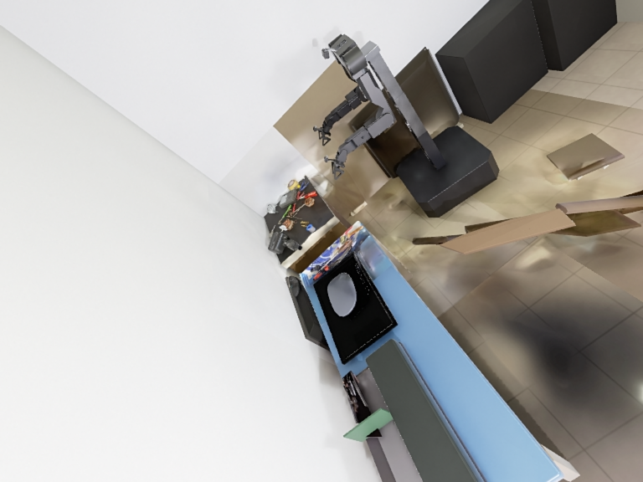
Operator: Now determine: point (113, 16) or the long dark grey slab seen at (392, 382), which is farther from the camera?
A) the long dark grey slab seen at (392, 382) B) point (113, 16)
Robot: B)
Operator: nearer the camera? point (496, 264) or point (526, 368)
A) point (526, 368) B) point (496, 264)
Robot: A)
Operator: Point (493, 64) or point (355, 325): which one is farther away from the camera?
A) point (355, 325) B) point (493, 64)
Robot: B)
